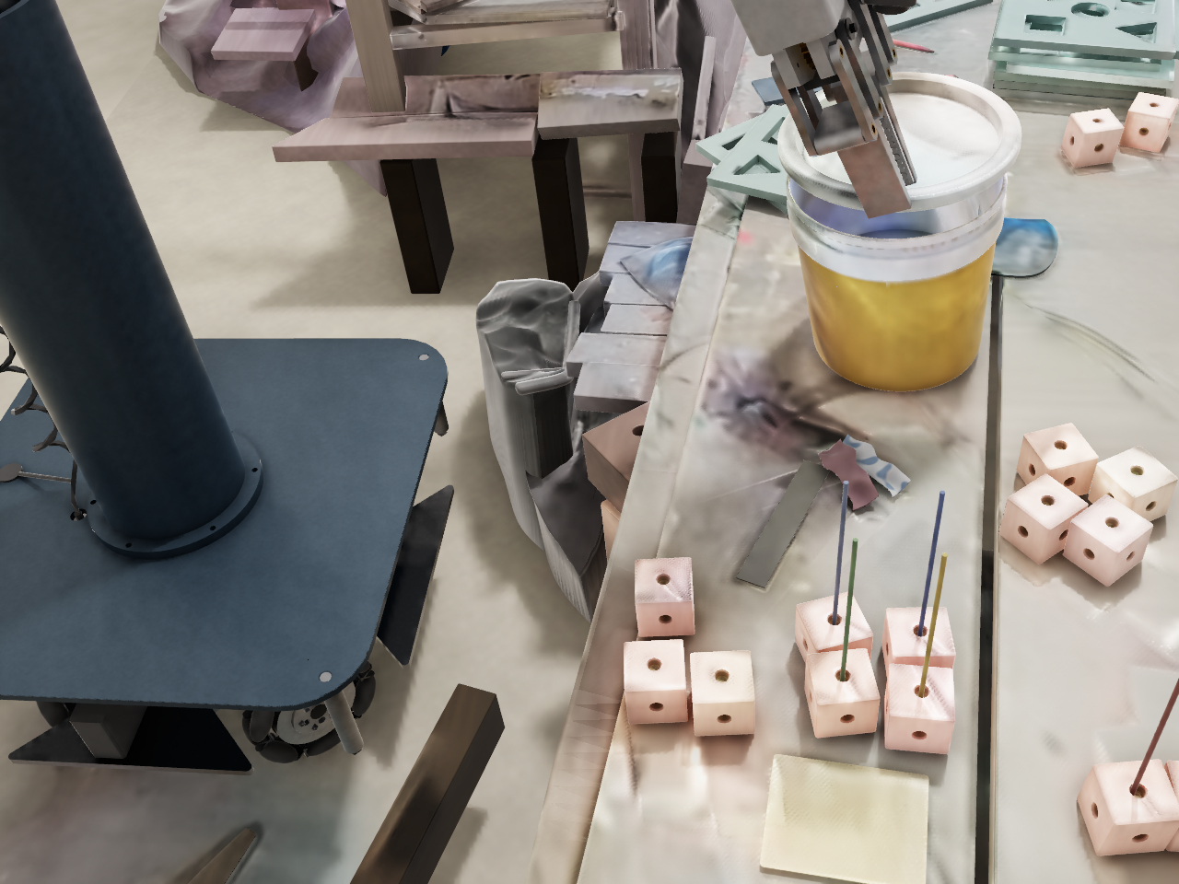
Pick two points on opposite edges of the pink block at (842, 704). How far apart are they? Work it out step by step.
Real size ≈ 4.0 cm
Edges: (837, 651), (846, 734)
Apparent size = sqrt((846 - 837)^2 + (734 - 651)^2) = 83 px
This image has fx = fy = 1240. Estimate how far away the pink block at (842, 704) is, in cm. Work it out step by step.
Distance from the camera = focal length * real size / apparent size = 1240 * 4.0 / 83 = 59.8 cm
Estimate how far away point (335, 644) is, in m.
1.185
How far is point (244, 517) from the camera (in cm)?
131.6
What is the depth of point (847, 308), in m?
0.728
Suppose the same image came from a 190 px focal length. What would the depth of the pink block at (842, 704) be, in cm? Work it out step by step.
Distance from the camera = focal length * real size / apparent size = 190 * 4.0 / 83 = 9.2 cm
